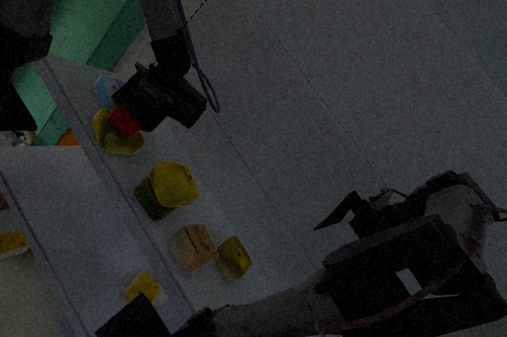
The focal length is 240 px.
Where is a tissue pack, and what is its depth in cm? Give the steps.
Position in the image: (194, 254)
Edges: (182, 227), (202, 266)
Apparent span = √((202 - 182)² + (266 - 227)²) = 44 px
True span ≈ 10.3 cm
Distance from the camera = focal length × true span / apparent span = 240 × 10.3 / 44 = 56.2 cm
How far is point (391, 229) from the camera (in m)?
0.260
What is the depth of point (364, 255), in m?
0.241
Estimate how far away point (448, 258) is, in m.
0.219
